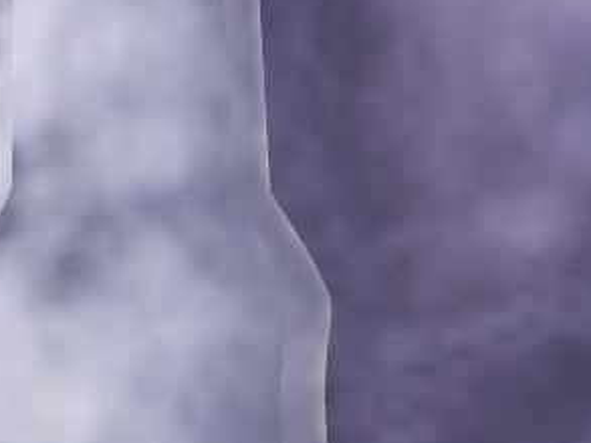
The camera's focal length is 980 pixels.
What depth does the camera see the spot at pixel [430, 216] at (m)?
Approx. 0.130 m
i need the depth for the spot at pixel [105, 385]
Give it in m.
Approx. 0.074 m
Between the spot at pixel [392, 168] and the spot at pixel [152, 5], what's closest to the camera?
The spot at pixel [152, 5]
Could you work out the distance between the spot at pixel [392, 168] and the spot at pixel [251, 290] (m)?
Approx. 0.054 m
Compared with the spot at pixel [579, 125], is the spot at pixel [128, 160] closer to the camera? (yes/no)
Yes
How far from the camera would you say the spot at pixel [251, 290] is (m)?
Approx. 0.078 m
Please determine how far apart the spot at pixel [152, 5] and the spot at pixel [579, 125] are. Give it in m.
Approx. 0.071 m
